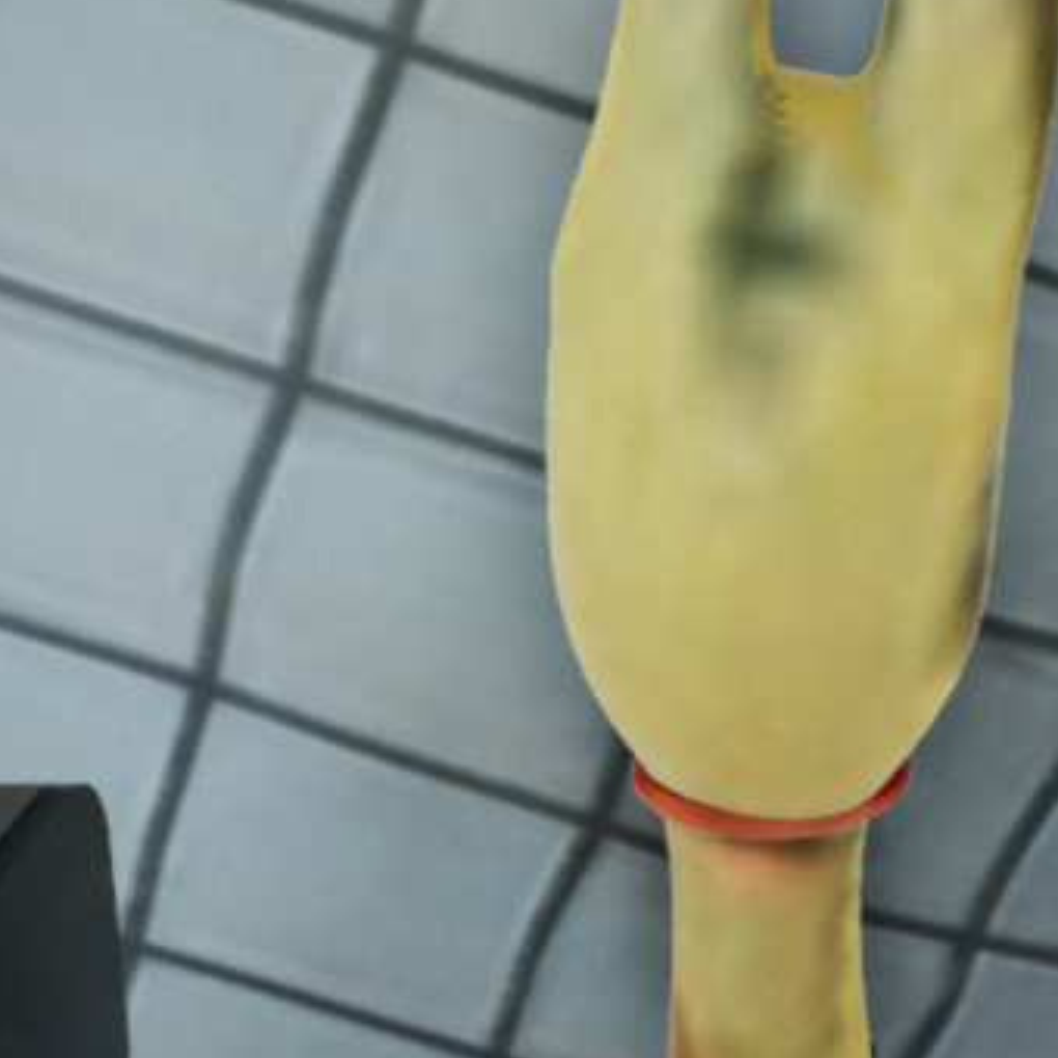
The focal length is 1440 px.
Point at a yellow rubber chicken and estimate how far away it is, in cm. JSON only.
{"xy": [760, 231], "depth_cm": 11.5}
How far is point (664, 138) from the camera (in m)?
0.12
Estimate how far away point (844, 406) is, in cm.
11.4
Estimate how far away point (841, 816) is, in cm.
14.0
